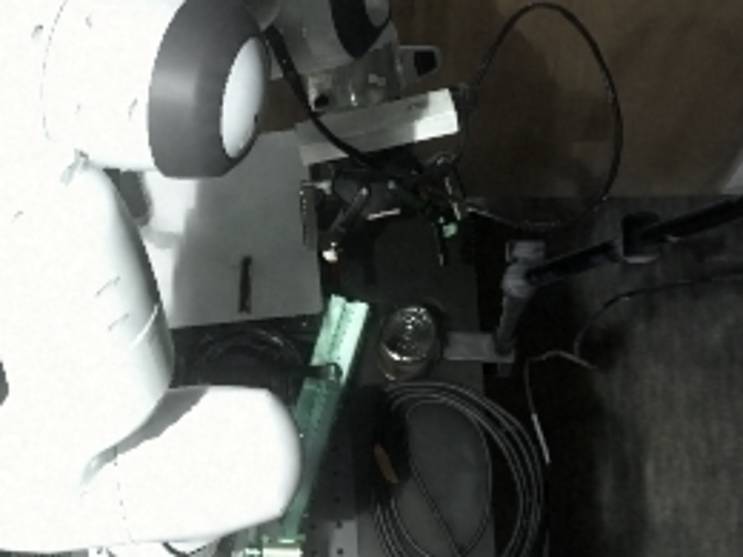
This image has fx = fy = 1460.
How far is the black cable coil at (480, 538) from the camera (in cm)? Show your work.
Actual size ~ 14.6 cm
Edges: (380, 538), (537, 538)
Size in the image = 537 - 380 = 157 px
Depth = focal length * actual size / size in the image = 1460 * 14.6 / 157 = 135.8 cm
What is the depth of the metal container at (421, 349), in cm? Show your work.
Actual size ~ 7.7 cm
Edges: (408, 302), (408, 379)
Size in the image = 379 - 302 = 77 px
Depth = focal length * actual size / size in the image = 1460 * 7.7 / 77 = 146.0 cm
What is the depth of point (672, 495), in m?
2.247
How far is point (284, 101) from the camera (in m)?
2.071
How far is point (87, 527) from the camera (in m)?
1.026
